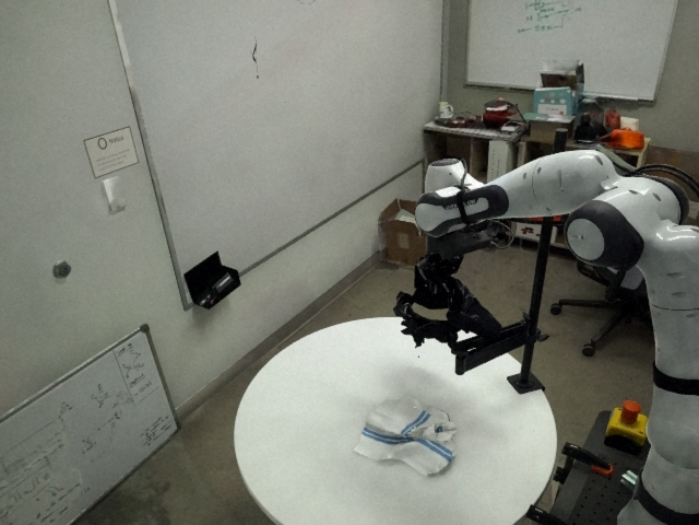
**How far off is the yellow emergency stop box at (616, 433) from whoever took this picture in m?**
approx. 1.27 meters

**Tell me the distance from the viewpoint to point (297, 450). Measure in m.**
approx. 1.47 meters

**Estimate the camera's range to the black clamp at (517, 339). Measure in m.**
approx. 1.51 meters

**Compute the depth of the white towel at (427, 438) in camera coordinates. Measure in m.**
approx. 1.40 meters

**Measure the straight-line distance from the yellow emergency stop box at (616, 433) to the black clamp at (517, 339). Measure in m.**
approx. 0.34 meters

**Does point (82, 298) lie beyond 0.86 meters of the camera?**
yes

